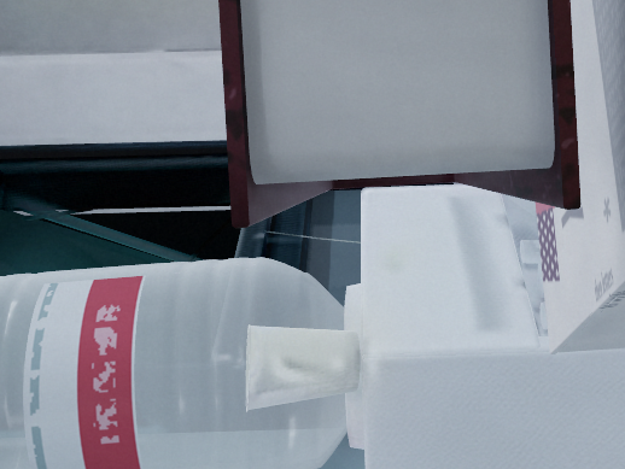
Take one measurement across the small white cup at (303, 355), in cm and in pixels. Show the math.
True size ≈ 6.5 cm
Endpoints: (303, 328), (303, 400)
Size in the image = 400 − 328 = 72 px
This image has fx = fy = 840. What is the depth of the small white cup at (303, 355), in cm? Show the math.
Depth = focal length × true size ÷ size in the image = 840 × 6.5 ÷ 72 = 75.8 cm
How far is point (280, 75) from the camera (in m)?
0.102
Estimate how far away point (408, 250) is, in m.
0.898
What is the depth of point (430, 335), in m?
0.782
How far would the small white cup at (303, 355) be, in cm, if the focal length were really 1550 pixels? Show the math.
Depth = focal length × true size ÷ size in the image = 1550 × 6.5 ÷ 72 = 139.9 cm
